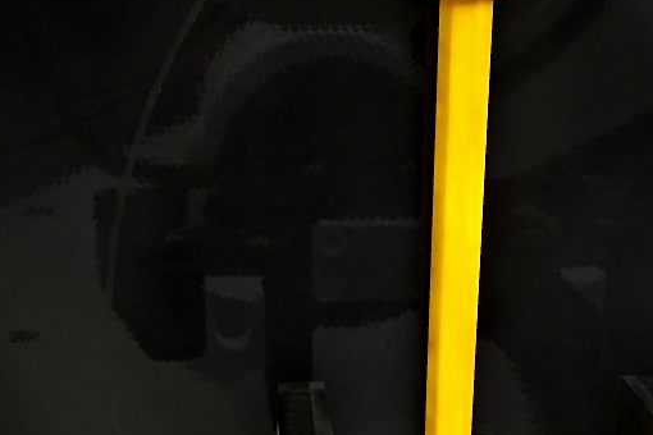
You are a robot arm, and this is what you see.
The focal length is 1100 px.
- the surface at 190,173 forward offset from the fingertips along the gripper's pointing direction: 1.1 cm
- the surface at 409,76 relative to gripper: 1.0 cm left / 5.4 cm up / 1.2 cm forward
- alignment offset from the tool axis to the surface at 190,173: 4.3 cm left / 4.0 cm up
